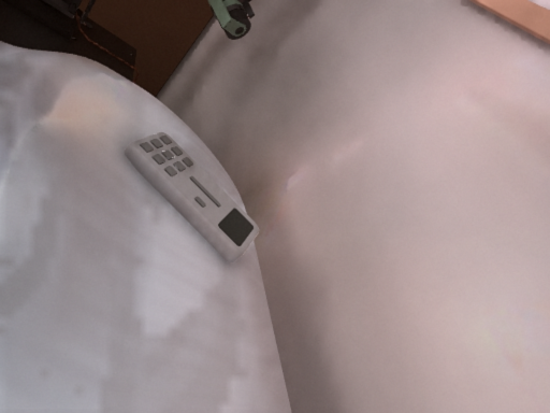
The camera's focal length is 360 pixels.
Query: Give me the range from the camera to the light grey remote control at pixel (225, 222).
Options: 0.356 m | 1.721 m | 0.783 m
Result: 0.356 m
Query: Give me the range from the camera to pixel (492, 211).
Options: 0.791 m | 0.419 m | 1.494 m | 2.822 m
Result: 0.419 m
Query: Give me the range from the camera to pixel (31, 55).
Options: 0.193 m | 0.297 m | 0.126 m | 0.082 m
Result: 0.297 m
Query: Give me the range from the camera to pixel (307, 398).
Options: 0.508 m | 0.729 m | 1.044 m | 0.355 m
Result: 0.508 m
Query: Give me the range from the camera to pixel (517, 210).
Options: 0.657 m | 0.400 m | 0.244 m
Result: 0.400 m
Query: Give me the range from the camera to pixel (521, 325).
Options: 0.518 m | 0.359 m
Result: 0.359 m
